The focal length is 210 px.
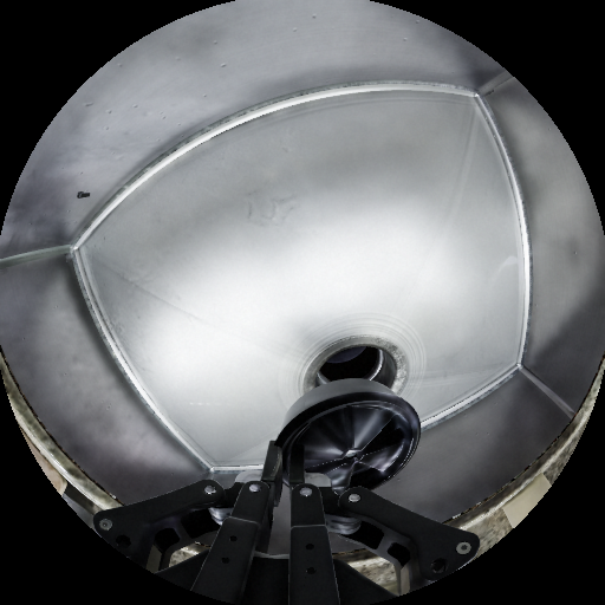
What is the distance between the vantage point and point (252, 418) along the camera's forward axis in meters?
0.216

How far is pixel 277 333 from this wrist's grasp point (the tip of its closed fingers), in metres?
0.102

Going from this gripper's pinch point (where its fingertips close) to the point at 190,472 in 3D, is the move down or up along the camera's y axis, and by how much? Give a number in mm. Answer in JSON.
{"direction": "down", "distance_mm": 157}

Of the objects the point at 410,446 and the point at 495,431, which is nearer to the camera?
the point at 410,446

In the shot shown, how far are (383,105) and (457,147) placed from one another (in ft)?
0.277

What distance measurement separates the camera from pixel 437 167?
139mm

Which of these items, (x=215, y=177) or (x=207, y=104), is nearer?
(x=207, y=104)

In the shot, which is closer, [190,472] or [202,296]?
[202,296]

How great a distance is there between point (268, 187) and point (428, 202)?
0.136 meters

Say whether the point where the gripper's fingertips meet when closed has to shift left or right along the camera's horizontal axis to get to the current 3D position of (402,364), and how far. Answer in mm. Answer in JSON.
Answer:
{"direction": "right", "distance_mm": 112}

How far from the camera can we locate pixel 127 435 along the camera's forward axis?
0.151 m

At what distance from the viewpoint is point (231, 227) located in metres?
0.156

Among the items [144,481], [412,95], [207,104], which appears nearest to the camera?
[207,104]

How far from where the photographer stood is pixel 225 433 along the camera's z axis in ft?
0.734

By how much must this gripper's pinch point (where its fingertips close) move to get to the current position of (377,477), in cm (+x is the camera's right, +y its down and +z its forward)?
(6.0, 3.0, -0.1)

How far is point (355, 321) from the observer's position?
0.602 feet

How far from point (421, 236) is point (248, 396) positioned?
0.229m

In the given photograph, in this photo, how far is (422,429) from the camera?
213 millimetres

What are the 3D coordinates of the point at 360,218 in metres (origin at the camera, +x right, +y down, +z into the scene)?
(0.046, -0.067, 0.156)

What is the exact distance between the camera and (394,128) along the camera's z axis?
129mm

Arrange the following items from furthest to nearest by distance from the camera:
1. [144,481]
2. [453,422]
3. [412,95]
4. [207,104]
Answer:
[453,422] > [144,481] > [412,95] > [207,104]

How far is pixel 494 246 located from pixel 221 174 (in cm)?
27.4

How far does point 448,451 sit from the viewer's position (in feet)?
0.545

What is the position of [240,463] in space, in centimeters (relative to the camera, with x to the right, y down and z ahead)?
(-9.2, 23.9, 24.3)

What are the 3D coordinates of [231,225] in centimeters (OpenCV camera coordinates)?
(-5.7, -6.1, 15.5)

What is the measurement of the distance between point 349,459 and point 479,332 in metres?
0.205

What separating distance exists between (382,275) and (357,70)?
0.179m
